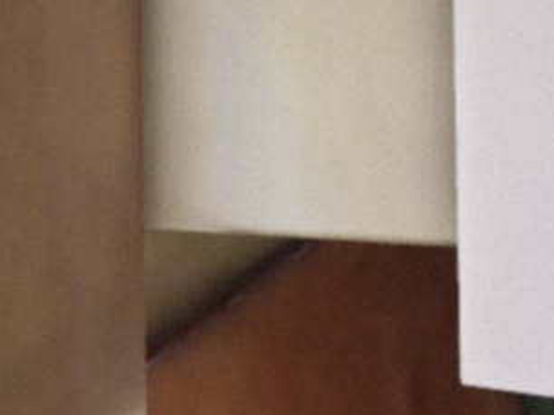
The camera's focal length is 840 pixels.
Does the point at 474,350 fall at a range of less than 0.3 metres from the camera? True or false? true
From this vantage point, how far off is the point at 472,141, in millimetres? 120
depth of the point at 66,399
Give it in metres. 0.149
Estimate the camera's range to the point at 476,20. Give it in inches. 4.5
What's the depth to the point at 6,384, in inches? 5.2
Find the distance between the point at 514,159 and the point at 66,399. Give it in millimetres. 88
